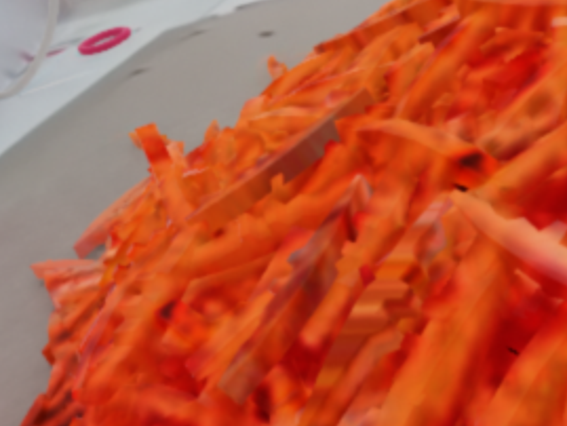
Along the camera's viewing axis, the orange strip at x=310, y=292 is 153 millimetres out.
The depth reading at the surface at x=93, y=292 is 282 millimetres.
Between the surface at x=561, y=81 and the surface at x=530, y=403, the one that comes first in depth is the surface at x=530, y=403.
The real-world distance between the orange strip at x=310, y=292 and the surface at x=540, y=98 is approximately 53 millimetres.
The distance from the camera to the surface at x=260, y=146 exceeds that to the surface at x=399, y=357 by 68 millimetres.
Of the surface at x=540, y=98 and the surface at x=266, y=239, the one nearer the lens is the surface at x=540, y=98.
